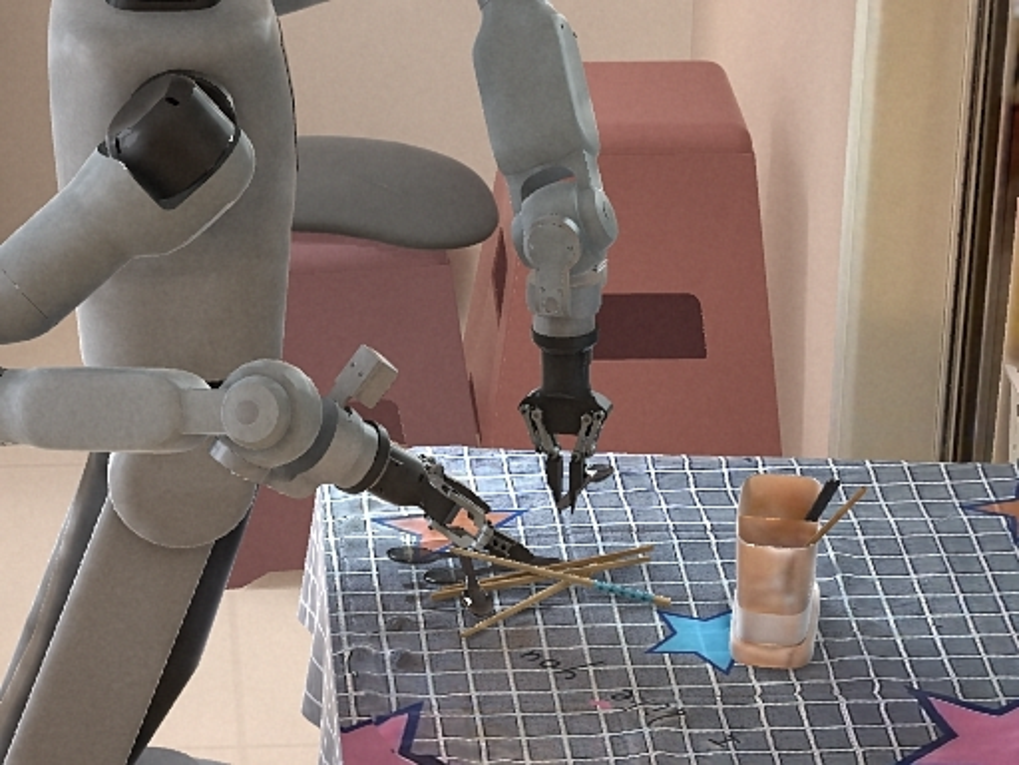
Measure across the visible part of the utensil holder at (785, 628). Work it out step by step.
True size ≈ 7.9 cm
Opposite edges: (736, 568), (815, 573)
Size in pixels = √((815 − 736)² + (573 − 568)²) = 79 px
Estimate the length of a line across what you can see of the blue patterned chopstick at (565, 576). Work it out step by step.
True size ≈ 24.0 cm
Opposite edges: (449, 547), (670, 603)
Size in pixels = √((670 − 449)² + (603 − 547)²) = 228 px
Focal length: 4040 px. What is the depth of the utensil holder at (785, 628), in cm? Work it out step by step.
Distance from the camera = focal length × true size ÷ size in pixels = 4040 × 7.9 ÷ 79 = 404.0 cm
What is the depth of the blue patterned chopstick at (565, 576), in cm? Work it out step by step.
Distance from the camera = focal length × true size ÷ size in pixels = 4040 × 24.0 ÷ 228 = 425.3 cm
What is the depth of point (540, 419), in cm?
406.0
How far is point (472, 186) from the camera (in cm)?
537.8
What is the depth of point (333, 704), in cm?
399.7
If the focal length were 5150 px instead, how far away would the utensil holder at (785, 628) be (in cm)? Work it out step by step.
Distance from the camera = focal length × true size ÷ size in pixels = 5150 × 7.9 ÷ 79 = 515.0 cm
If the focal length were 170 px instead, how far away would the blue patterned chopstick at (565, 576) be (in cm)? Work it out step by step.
Distance from the camera = focal length × true size ÷ size in pixels = 170 × 24.0 ÷ 228 = 17.9 cm
